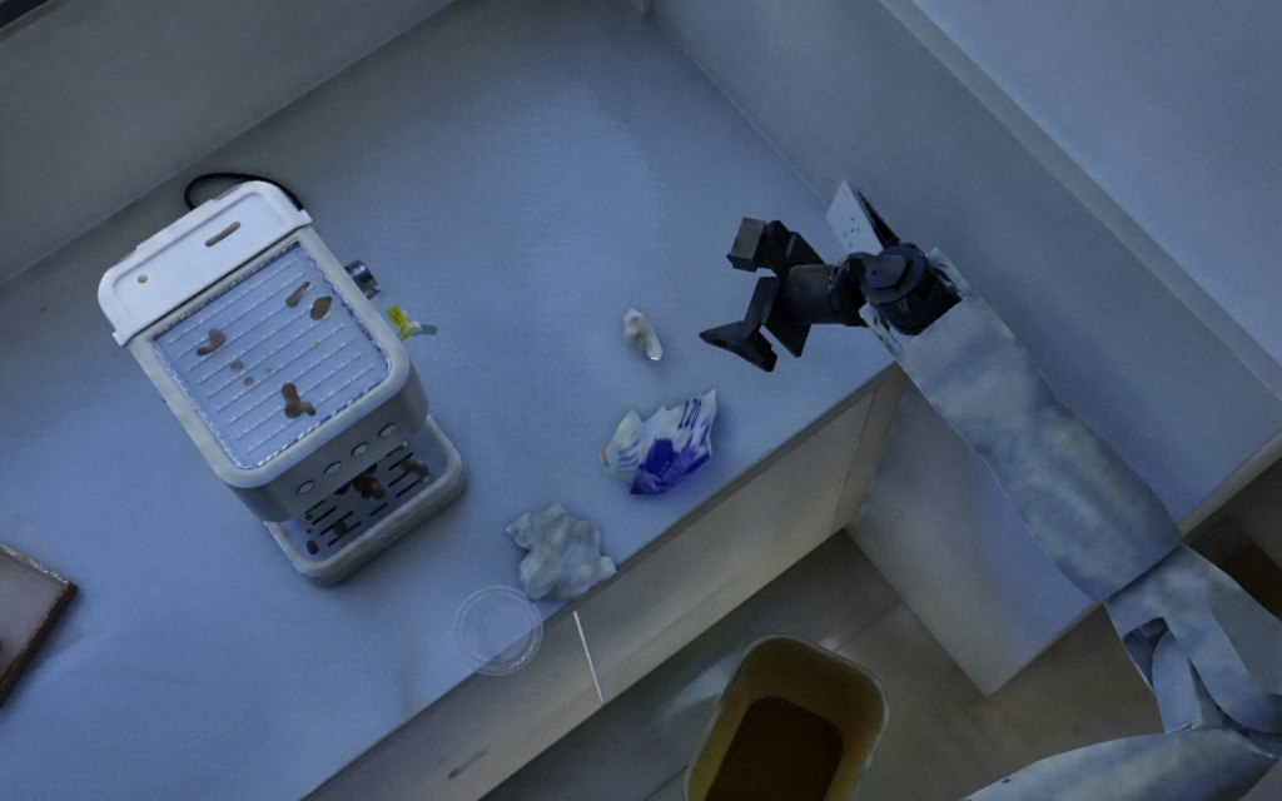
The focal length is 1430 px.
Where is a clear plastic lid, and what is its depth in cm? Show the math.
Location: (501, 617)
Edges: (465, 599), (528, 662)
Apparent size = sqrt((528 - 465)^2 + (662 - 599)^2) = 89 px
Actual size: about 8.8 cm
Depth = focal length * actual size / apparent size = 1430 * 8.8 / 89 = 141.4 cm
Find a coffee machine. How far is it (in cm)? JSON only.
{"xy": [292, 414], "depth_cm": 117.9}
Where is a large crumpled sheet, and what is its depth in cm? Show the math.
Location: (575, 543)
Edges: (547, 509), (575, 599)
Apparent size = sqrt((575 - 547)^2 + (599 - 509)^2) = 94 px
Actual size: about 9.3 cm
Depth = focal length * actual size / apparent size = 1430 * 9.3 / 94 = 141.5 cm
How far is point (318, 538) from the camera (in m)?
1.393
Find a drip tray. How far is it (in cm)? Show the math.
Location: (312, 547)
Edges: (295, 546), (440, 448)
Apparent size = sqrt((440 - 295)^2 + (546 - 448)^2) = 175 px
Actual size: about 16.9 cm
Depth = focal length * actual size / apparent size = 1430 * 16.9 / 175 = 138.1 cm
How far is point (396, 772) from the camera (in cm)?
158.4
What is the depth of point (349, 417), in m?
1.177
